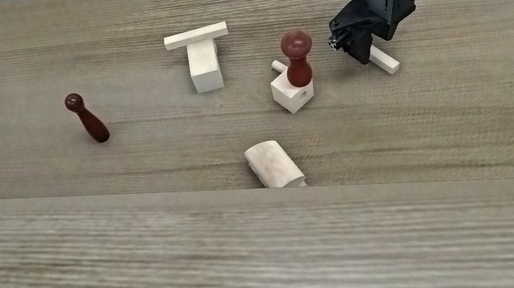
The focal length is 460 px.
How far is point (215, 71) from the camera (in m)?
0.47
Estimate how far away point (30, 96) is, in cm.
55.7
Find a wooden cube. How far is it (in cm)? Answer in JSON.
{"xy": [297, 95], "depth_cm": 44.3}
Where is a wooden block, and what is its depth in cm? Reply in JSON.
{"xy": [268, 160], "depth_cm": 40.7}
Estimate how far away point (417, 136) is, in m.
0.42
